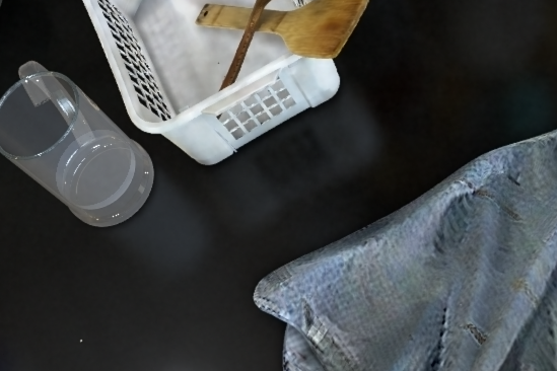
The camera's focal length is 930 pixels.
Question: Figure out the length of the clear mug. Give it in centimeters. No need to be exact. Digits only.
Answer: 17

Question: What's the 3D distance the light wooden spatula at (323, 28) to the clear mug at (81, 138)? Give it in centimeters. No need to be exact. Digits only.
Answer: 23

Question: Ignore everything else; how wide is the clear mug? Give it in centimeters. No need to be exact. Digits only.
Answer: 9

Question: Estimate the camera's range to the clear mug. Give it in centimeters. No need to be exact. Digits only.
Answer: 80

Question: What is the depth value of the light wooden spatula at (323, 28)? Give it in centimeters. No need to be exact. Digits only.
Answer: 75

